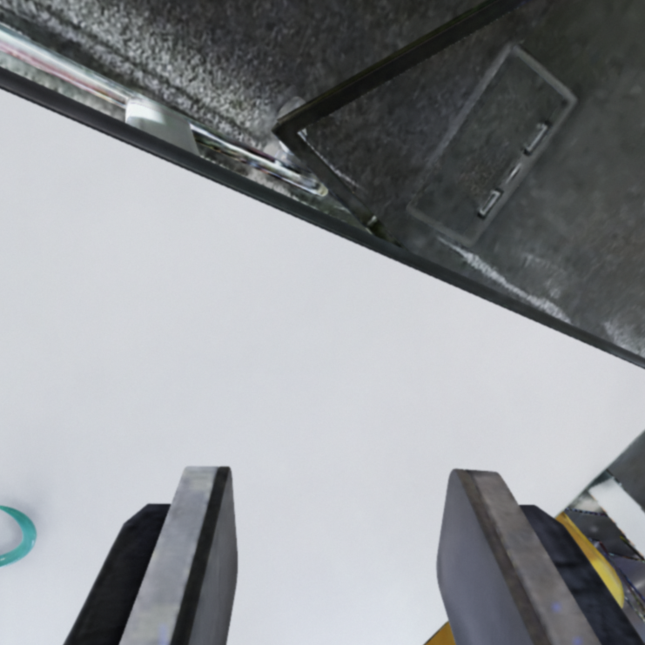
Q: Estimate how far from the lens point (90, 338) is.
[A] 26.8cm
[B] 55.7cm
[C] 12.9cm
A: A
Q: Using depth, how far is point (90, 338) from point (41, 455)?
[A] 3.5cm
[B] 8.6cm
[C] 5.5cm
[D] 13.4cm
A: B
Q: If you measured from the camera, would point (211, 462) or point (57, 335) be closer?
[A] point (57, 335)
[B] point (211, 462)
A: A
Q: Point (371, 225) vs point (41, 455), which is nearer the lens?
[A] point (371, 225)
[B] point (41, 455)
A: B
